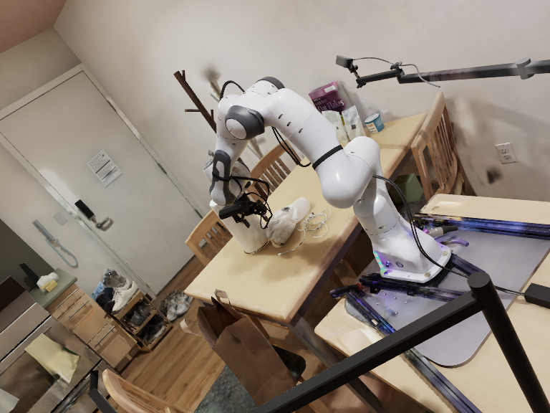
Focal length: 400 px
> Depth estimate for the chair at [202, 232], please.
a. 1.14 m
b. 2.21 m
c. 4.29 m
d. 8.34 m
b. 2.21 m
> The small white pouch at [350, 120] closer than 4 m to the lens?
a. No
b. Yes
b. Yes
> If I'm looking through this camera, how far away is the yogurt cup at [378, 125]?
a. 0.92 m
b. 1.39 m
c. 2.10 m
c. 2.10 m
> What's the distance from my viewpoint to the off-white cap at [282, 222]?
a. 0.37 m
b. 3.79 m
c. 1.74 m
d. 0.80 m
c. 1.74 m
